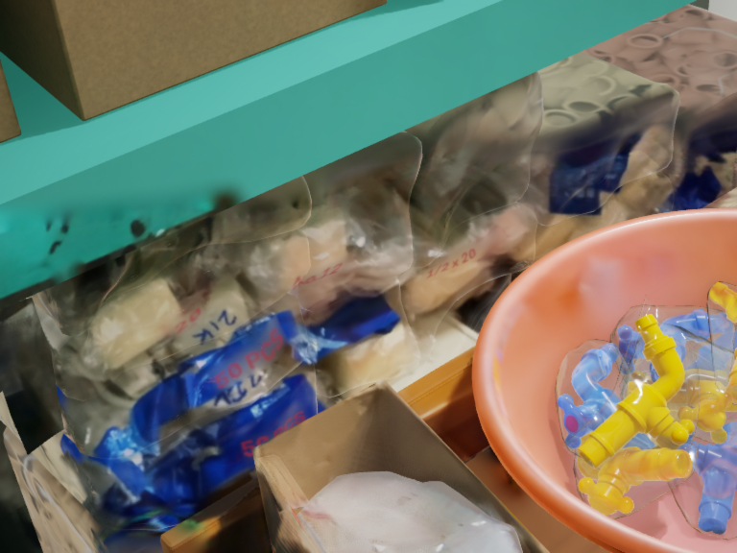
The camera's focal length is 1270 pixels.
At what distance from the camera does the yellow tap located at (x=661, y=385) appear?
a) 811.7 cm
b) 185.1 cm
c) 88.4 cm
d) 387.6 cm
c
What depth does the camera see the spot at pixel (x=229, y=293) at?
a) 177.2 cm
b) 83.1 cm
b
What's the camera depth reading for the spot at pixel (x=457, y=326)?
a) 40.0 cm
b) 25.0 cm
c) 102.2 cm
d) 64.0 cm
c
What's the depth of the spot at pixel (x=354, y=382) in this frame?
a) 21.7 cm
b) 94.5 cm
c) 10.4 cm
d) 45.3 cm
b
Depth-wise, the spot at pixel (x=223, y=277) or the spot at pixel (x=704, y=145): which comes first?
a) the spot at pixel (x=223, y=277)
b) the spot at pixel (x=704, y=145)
a
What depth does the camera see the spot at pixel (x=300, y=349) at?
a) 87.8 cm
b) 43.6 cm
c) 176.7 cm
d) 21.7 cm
a
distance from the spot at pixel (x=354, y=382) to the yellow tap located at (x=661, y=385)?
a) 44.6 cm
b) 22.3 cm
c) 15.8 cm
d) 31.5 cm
b
